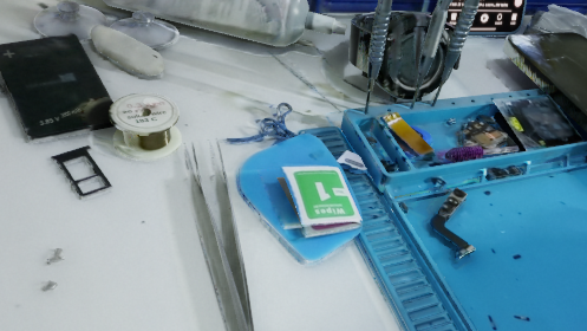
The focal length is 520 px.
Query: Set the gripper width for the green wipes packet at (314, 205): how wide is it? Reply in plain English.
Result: The green wipes packet at (314, 205): about 2.9 cm.
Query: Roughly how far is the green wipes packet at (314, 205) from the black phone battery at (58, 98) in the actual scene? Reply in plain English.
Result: It's about 15.4 cm.
